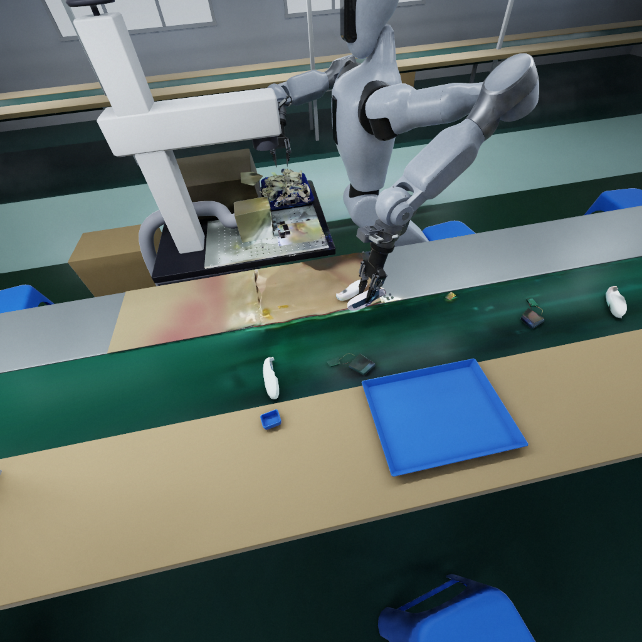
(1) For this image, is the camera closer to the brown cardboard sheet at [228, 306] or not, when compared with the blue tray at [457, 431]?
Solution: no
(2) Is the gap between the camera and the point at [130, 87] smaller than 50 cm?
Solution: no
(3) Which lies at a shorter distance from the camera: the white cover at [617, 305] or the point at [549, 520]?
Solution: white cover at [617, 305]
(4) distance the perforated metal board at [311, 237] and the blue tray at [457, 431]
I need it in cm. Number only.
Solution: 92.6
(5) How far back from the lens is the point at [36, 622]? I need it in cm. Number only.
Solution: 116.5
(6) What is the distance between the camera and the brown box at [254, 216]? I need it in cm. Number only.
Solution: 132.5
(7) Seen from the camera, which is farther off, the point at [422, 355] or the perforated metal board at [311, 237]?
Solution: perforated metal board at [311, 237]
